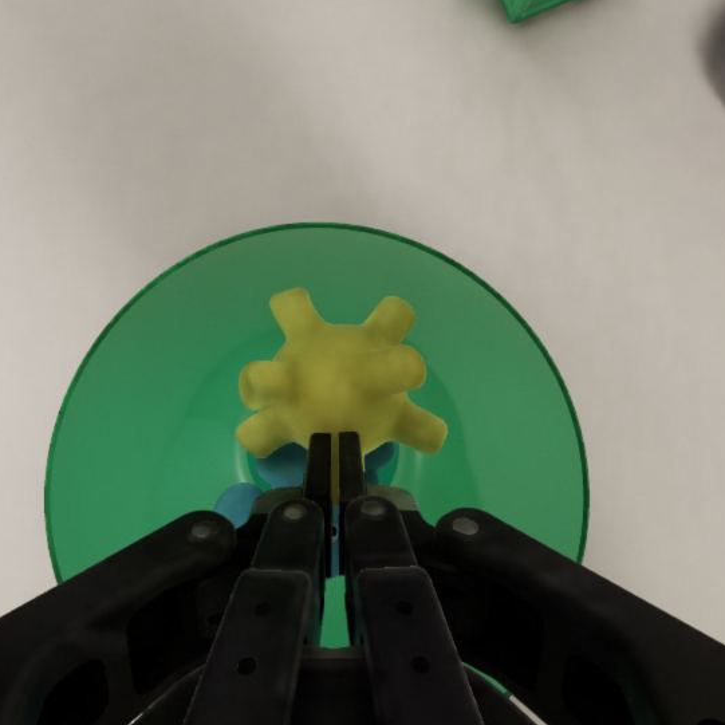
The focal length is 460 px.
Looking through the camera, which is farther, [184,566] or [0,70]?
[0,70]

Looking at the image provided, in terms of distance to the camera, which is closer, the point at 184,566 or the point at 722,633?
the point at 184,566

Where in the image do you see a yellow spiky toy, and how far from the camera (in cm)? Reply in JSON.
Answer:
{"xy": [363, 357], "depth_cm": 14.1}

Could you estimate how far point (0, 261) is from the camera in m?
0.203

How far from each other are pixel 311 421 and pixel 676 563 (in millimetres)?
189

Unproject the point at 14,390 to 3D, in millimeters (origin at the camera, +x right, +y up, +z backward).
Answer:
(-163, -13, -202)

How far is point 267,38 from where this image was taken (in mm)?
216

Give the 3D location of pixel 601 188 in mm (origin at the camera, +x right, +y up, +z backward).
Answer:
(114, 85, -225)

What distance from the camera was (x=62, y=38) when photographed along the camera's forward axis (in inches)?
8.24

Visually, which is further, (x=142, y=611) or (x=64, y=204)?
(x=64, y=204)

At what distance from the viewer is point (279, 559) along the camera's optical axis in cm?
8.4

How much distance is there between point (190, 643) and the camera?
0.093 meters

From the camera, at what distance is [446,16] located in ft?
0.731

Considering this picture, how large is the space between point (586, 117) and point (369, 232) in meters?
0.165

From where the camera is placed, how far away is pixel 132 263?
0.682ft

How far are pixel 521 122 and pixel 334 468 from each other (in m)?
0.194

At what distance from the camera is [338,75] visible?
21.8 centimetres

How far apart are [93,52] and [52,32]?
0.023 m
